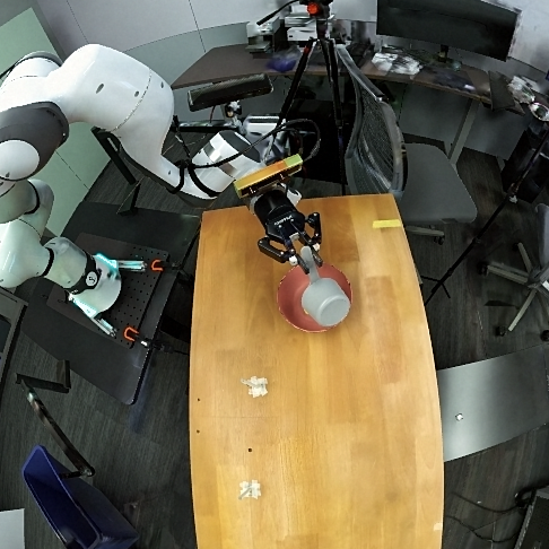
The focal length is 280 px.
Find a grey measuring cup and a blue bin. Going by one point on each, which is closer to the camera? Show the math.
Grey measuring cup: at (328, 308), depth: about 50.6 cm
Blue bin: at (73, 499), depth: about 60.5 cm
Depths: 50.6 < 60.5
Answer: grey measuring cup
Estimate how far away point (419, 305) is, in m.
0.64
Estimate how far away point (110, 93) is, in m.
0.24
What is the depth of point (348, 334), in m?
0.64
